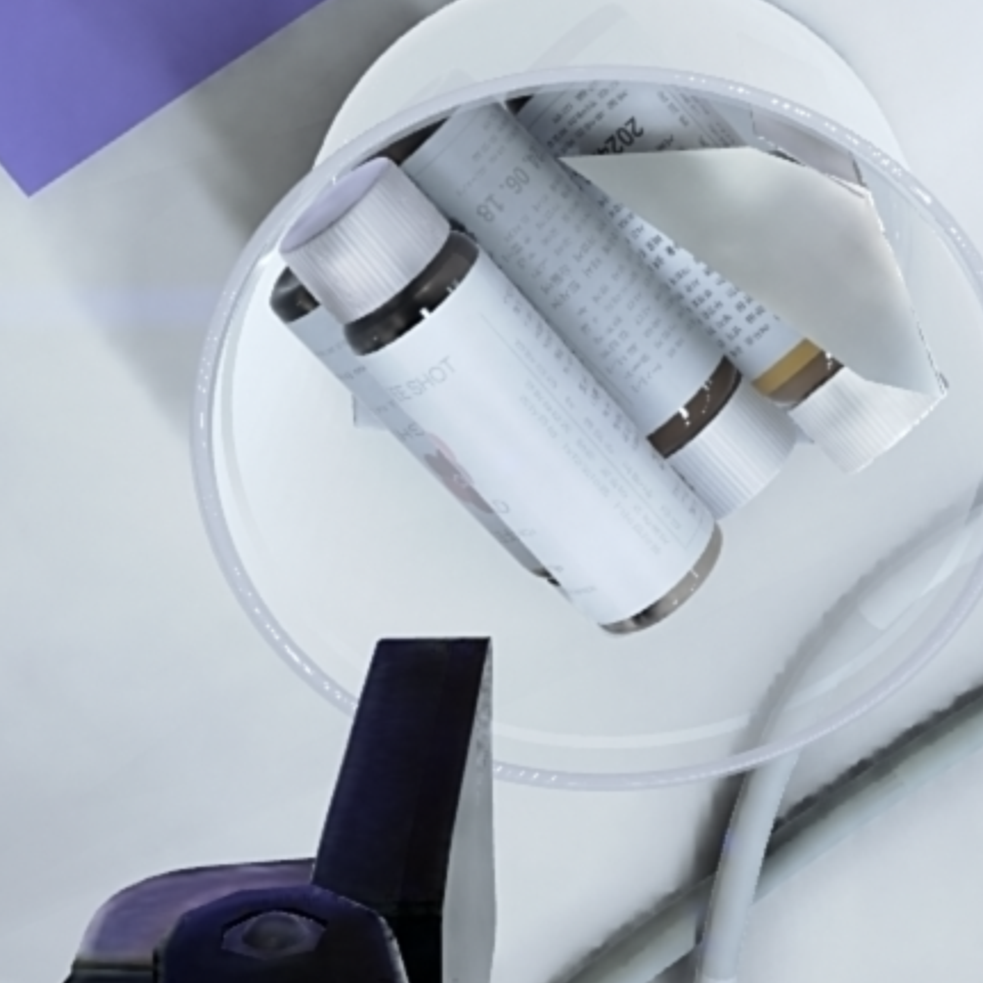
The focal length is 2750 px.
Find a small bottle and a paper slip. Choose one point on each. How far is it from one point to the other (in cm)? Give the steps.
Small bottle: pixel (550, 482), depth ≈ 39.5 cm
Paper slip: pixel (829, 261), depth ≈ 39.7 cm
Gap in the image plane ≈ 5.1 cm
Depth gap = 39.7 − 39.5 = 0.2 cm
Distance = √(gap in the image plane² + depth gap²) = √(5.1² + 0.2²) = 5.1 cm
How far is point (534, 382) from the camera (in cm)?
39.2
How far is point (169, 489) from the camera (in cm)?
47.2
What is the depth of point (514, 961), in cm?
51.8
